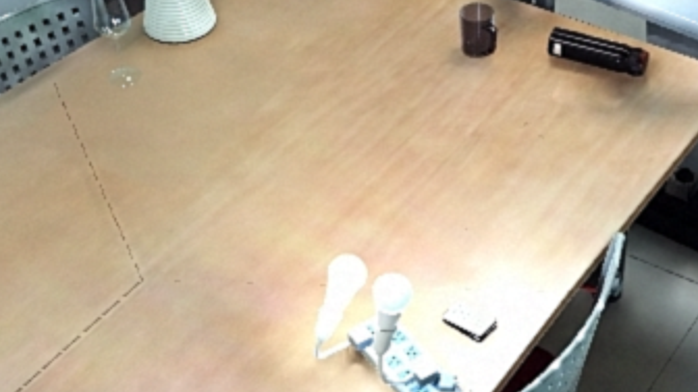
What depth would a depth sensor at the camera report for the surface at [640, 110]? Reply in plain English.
Roughly 8.8 feet.
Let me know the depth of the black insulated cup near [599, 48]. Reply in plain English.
Close to 9.0 feet.
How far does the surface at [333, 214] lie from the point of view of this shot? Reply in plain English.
About 8.2 feet from the camera.
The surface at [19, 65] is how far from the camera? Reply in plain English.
I'd estimate 9.9 feet.
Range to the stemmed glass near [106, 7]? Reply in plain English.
It's roughly 8.9 feet from the lens.
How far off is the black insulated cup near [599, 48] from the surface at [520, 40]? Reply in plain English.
My estimate is 0.7 feet.
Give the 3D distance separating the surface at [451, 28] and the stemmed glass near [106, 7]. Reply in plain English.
Close to 2.5 feet.
